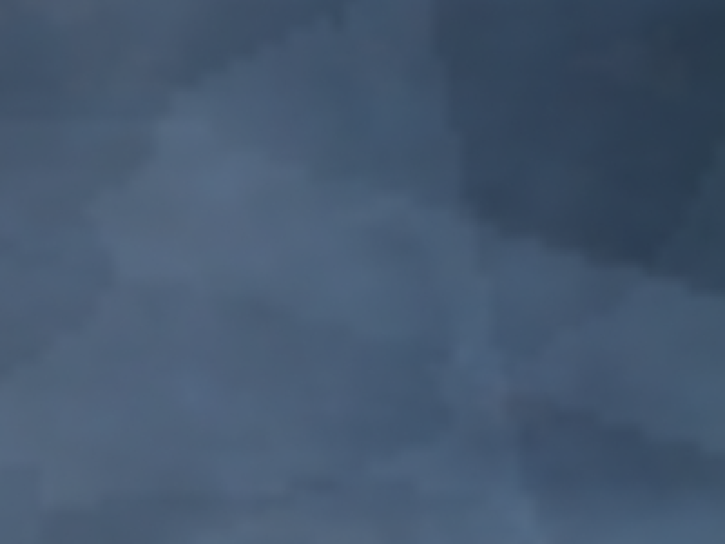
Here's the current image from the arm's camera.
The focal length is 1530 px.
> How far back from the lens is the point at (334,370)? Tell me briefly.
Roughly 8.4 cm.
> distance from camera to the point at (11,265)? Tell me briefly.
Estimated at 8.0 cm.
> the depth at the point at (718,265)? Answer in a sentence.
I'd say 8.3 cm.
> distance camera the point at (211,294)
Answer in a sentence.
The depth is 8.1 cm.
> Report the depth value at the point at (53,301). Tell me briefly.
8.1 cm from the camera.
